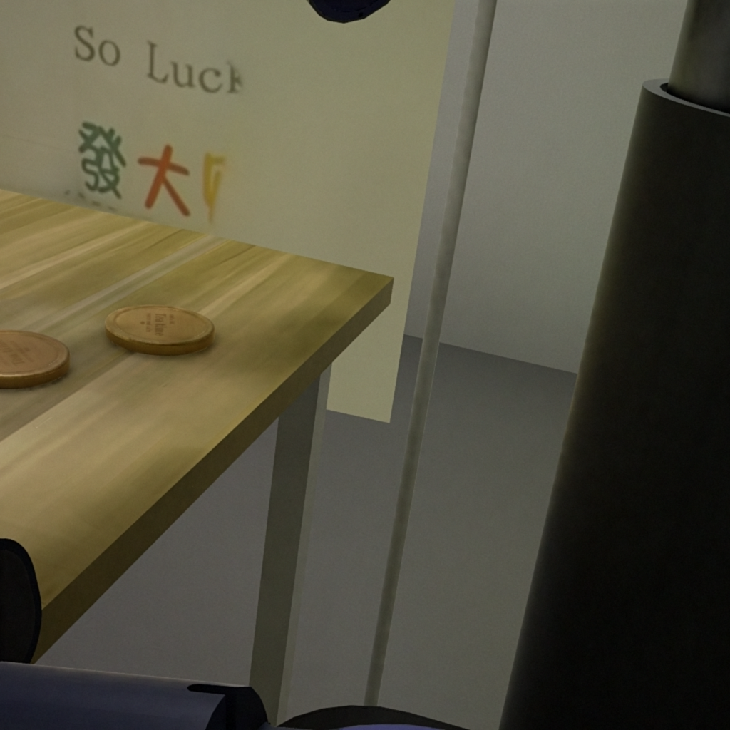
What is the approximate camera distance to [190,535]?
188.6 centimetres

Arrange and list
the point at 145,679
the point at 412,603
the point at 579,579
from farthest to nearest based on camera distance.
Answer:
the point at 412,603 > the point at 579,579 > the point at 145,679

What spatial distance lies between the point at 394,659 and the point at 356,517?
0.411 m

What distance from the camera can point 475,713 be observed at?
5.102 ft

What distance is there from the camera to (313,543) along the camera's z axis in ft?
6.281

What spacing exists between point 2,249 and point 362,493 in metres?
1.298

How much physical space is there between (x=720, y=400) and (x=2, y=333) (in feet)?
1.576

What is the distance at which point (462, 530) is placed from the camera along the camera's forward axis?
202.6 cm

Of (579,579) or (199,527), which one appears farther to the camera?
(199,527)

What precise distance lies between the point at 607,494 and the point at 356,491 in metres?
1.678

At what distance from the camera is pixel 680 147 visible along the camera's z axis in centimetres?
39.6

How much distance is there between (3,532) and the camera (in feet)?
1.679

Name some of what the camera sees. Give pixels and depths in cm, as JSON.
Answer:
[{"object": "wooden coaster", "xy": [180, 338], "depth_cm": 73.9}]

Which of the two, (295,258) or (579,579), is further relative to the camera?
(295,258)

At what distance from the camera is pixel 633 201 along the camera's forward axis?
1.398ft

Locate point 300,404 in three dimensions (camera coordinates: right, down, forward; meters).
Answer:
(-0.060, 0.037, 0.997)

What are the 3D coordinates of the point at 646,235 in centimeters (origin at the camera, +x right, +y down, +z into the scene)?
(10.9, -5.0, 41.5)

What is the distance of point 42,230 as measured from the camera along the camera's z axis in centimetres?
94.9
